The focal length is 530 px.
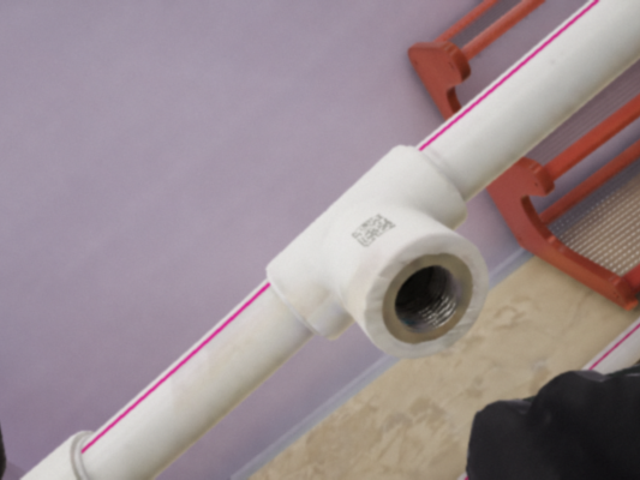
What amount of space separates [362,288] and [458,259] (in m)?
0.03

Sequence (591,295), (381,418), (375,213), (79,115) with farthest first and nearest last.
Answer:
(381,418), (591,295), (79,115), (375,213)

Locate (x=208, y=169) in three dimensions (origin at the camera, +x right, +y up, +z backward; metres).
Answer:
(-0.127, 0.080, -0.597)

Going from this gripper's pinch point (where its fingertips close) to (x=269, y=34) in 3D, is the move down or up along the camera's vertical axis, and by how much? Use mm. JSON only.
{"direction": "up", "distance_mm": 246}

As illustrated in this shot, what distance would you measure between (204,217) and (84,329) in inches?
7.98

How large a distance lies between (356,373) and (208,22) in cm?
49.2

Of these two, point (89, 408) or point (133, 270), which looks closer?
point (133, 270)

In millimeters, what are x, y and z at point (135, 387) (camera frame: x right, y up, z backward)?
(-240, -191, -675)

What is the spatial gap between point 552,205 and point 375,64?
30.0 cm

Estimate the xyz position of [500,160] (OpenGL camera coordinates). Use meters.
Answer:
(0.057, 0.025, -0.169)

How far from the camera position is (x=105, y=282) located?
616 mm

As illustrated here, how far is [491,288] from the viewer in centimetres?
71.3

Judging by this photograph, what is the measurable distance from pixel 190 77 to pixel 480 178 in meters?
0.46

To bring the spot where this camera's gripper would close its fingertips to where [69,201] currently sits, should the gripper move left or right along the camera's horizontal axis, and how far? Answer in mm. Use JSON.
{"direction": "left", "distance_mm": 267}

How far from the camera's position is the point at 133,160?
0.57 metres

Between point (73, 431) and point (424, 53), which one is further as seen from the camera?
point (73, 431)

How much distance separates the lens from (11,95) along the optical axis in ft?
1.72

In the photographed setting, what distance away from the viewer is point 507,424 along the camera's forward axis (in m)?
0.08

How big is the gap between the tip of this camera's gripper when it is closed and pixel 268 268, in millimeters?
88

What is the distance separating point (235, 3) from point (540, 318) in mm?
479

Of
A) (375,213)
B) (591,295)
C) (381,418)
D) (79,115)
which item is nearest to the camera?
(375,213)

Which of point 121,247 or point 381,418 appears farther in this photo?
point 381,418

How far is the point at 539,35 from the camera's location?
2.076 ft

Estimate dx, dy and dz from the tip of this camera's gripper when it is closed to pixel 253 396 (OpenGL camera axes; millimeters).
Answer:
(-80, -189, -635)

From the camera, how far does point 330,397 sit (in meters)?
0.75

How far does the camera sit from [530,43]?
63.4 cm

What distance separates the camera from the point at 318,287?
0.531 feet
